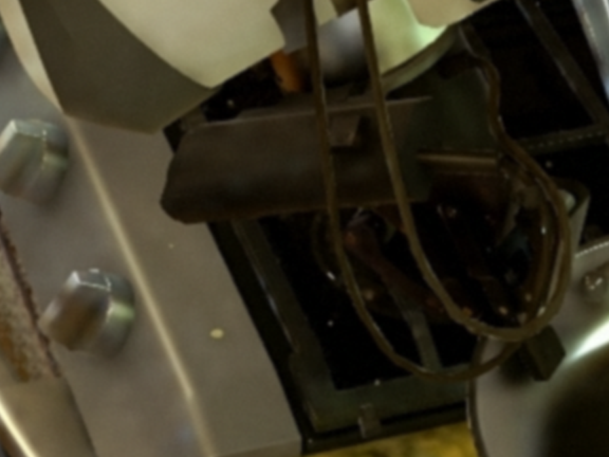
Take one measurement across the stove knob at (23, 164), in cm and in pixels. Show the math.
True size ≈ 4.5 cm
Opposite edges: (12, 196), (39, 120)
Size in pixels = √((39 - 12)² + (196 - 120)²) = 81 px
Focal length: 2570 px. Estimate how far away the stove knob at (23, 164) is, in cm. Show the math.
Depth = focal length × true size / size in pixels = 2570 × 4.5 / 81 = 142.8 cm
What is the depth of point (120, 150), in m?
1.410
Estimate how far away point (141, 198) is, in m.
1.385
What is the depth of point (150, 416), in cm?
130.9
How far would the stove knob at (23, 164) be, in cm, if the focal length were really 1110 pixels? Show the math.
Depth = focal length × true size / size in pixels = 1110 × 4.5 / 81 = 61.7 cm
